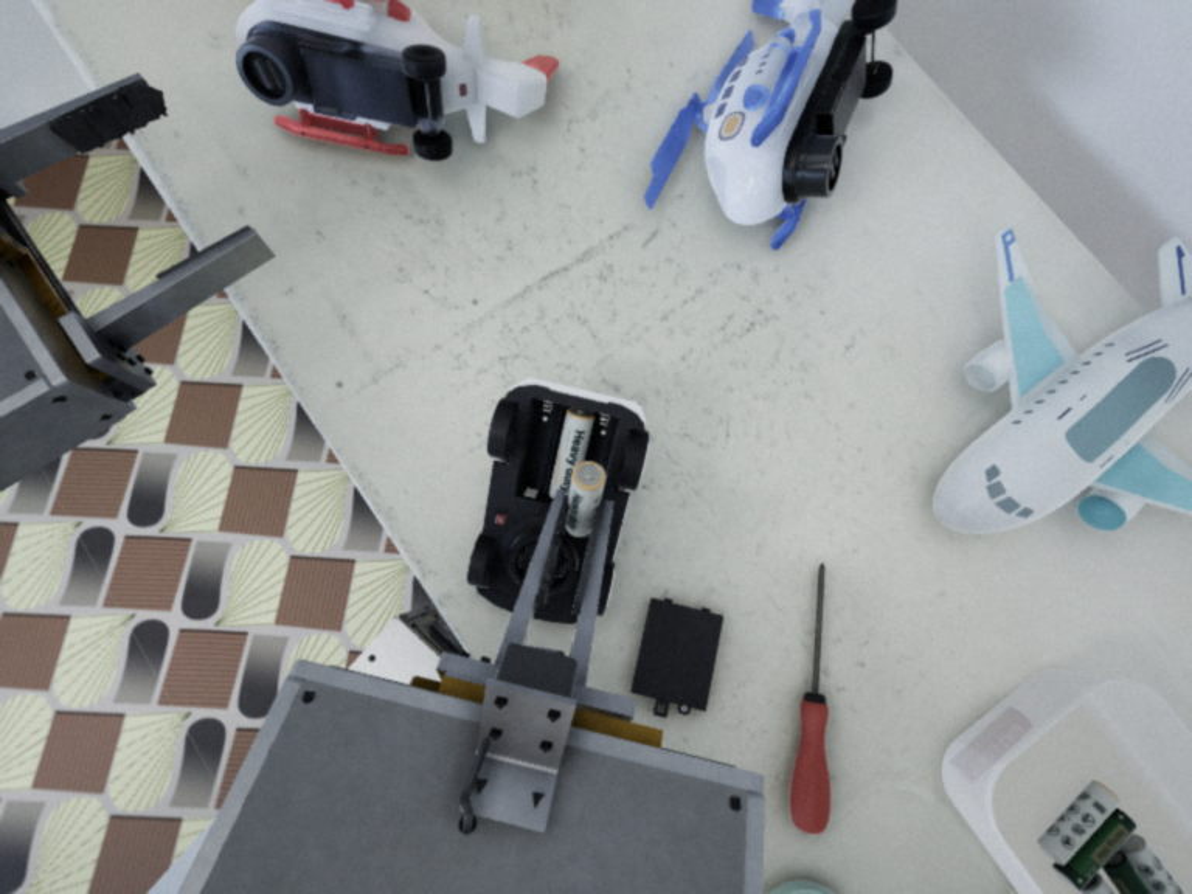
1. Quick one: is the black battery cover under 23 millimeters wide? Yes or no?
no
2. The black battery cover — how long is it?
Roughly 63 millimeters.
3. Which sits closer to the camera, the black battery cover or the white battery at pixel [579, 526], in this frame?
Going with the white battery.
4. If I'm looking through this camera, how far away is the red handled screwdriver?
Looks like 313 millimeters.
